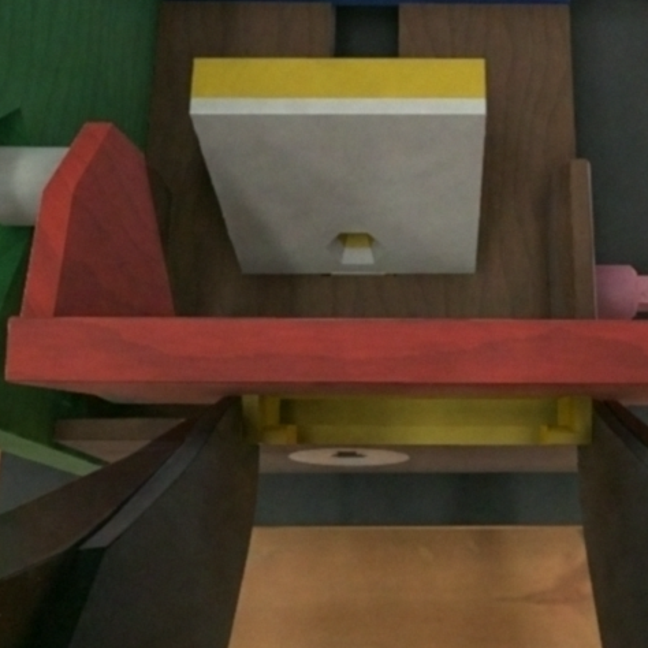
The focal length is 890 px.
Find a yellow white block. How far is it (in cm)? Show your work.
Pixel: (321, 163)
Edge pixels: (206, 166), (482, 167)
Size in pixels = √((482 - 206)² + (167 - 166)²) = 276 px
Real size ≈ 5.2 cm
Distance = focal length · real size / size in pixels = 890 · 5.2 / 276 = 16.8 cm
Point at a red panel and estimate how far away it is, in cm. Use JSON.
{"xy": [330, 380], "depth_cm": 11.0}
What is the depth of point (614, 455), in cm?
12.4
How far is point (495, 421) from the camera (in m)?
0.149
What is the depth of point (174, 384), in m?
0.114
